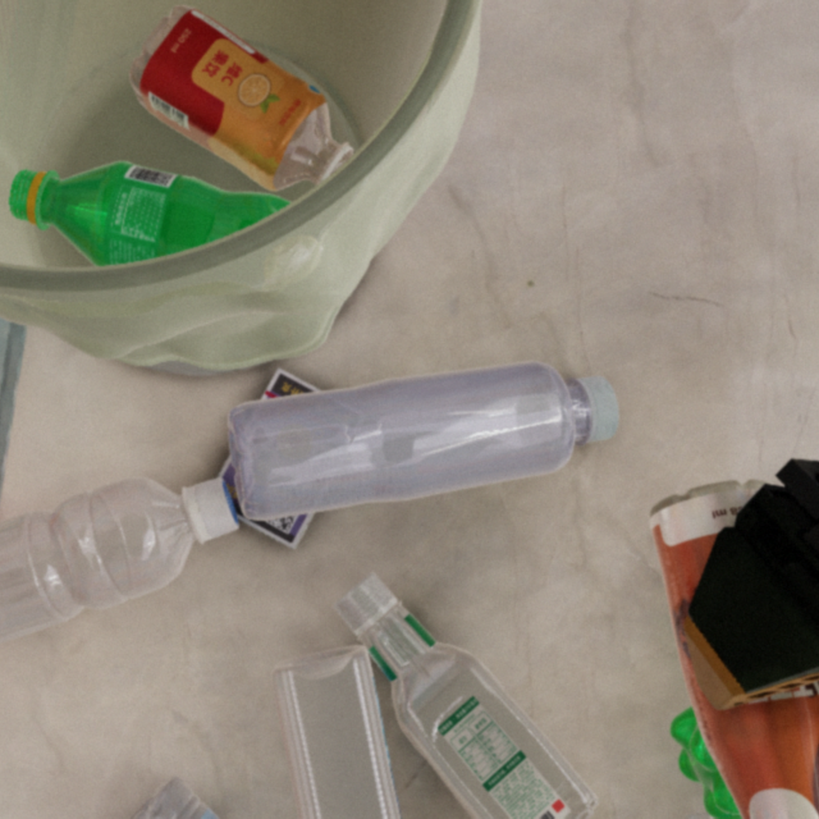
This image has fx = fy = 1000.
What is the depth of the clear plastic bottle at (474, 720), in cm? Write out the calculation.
Actual size ≈ 5.4 cm
Opposite edges: (427, 761), (507, 693)
Apparent size = √((507 − 427)² + (761 − 693)²) = 105 px
Distance from the camera = focal length × actual size ÷ apparent size = 1000 × 5.4 ÷ 105 = 51.4 cm
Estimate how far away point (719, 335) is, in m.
0.60
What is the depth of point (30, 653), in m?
0.57
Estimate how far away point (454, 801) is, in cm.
56.4
